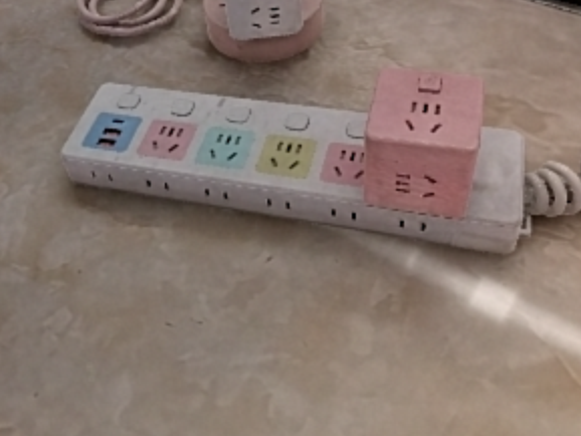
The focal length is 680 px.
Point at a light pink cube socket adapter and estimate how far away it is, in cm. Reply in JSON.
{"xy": [429, 121], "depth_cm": 36.7}
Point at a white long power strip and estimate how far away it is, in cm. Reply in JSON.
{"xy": [272, 139], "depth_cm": 45.3}
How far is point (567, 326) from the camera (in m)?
0.373
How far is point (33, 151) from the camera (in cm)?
51.6
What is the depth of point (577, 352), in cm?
36.3
